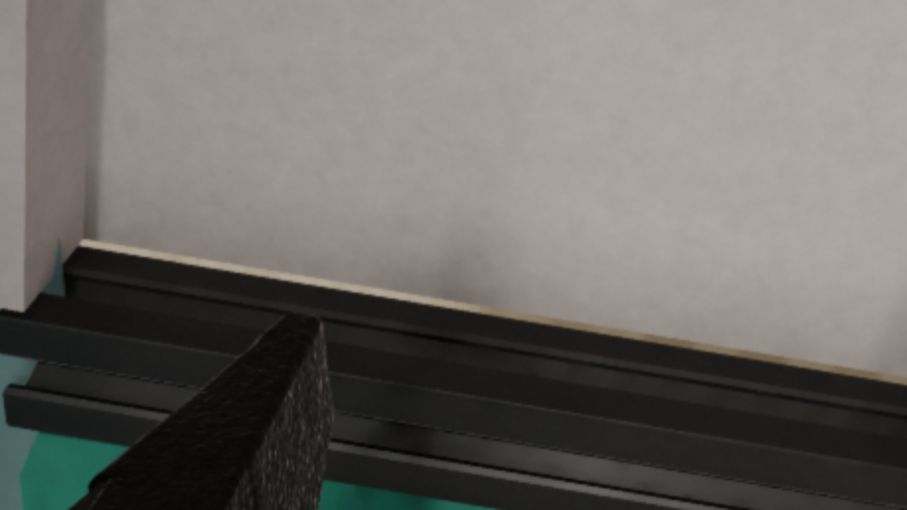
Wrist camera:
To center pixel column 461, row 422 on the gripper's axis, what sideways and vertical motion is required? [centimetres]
left by 2.4 centimetres / down by 3.7 centimetres
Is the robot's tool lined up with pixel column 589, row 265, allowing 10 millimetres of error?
no
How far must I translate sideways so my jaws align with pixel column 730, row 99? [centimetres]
right by 1.3 centimetres
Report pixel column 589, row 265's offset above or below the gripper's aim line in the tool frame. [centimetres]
down by 2.4 centimetres
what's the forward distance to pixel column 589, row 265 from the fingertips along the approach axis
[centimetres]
6.7 centimetres
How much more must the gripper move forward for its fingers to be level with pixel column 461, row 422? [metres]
0.048 metres
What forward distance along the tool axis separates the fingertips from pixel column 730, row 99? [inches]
2.6 inches
